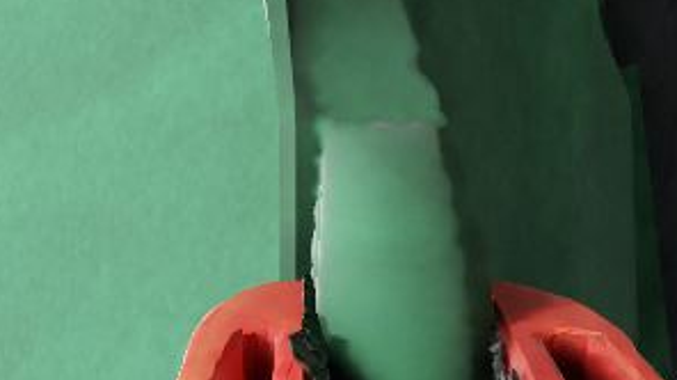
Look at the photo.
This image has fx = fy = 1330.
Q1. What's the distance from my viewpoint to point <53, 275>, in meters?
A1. approx. 0.351 m

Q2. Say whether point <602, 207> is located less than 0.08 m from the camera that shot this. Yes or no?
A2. no

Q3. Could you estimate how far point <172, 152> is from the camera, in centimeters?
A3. approx. 33.4 cm

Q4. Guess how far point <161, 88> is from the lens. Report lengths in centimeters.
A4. approx. 34.3 cm

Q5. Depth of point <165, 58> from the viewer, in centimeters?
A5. approx. 34.5 cm

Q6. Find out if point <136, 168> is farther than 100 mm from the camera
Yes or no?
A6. yes

